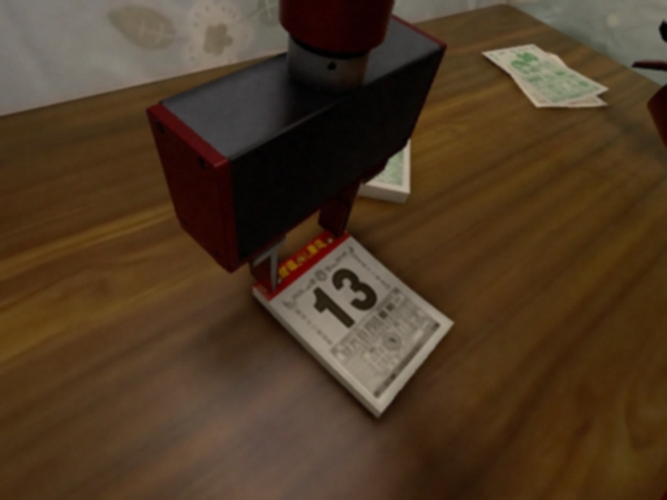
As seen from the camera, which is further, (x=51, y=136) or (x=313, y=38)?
(x=51, y=136)

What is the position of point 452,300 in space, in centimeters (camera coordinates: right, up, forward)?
(10.3, -4.3, 32.3)

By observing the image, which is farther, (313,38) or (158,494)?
(158,494)

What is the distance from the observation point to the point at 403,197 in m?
0.377

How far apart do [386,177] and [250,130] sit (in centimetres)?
25.3

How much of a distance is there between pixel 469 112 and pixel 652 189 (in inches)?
9.42

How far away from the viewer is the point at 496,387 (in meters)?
0.282

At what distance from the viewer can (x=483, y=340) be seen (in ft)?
0.996

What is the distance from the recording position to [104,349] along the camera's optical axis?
0.260 m

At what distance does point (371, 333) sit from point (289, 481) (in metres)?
0.108

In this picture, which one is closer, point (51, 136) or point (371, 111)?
point (371, 111)

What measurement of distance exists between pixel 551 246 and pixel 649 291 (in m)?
0.096

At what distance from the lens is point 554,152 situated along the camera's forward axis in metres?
0.475

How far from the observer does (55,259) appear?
295mm

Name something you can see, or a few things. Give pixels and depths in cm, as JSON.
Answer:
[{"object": "green printed paper", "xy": [526, 59], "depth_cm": 61.6}]

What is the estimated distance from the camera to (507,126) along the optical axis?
19.53 inches

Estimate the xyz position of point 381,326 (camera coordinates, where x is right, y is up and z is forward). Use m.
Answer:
(0.036, -0.057, 0.281)

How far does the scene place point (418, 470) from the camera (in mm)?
242
